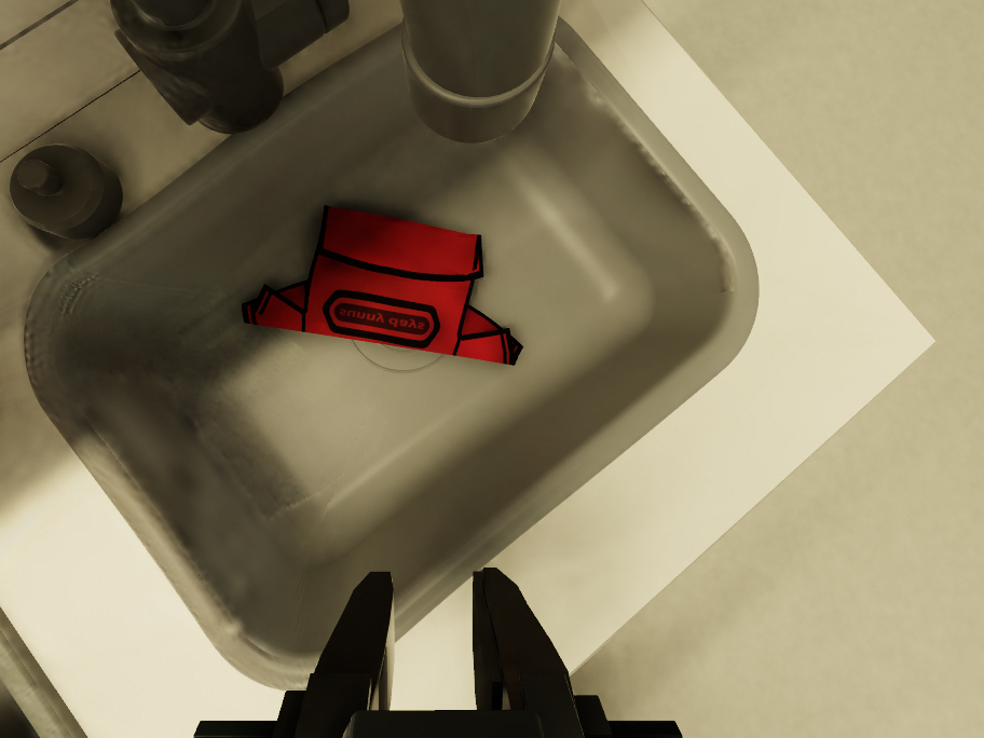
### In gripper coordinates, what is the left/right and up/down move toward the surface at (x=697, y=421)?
10.1 centimeters right and 3.3 centimeters up

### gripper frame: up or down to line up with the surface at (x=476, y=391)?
up

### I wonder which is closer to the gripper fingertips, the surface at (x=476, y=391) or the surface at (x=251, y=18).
the surface at (x=476, y=391)

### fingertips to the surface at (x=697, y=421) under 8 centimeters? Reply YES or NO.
NO

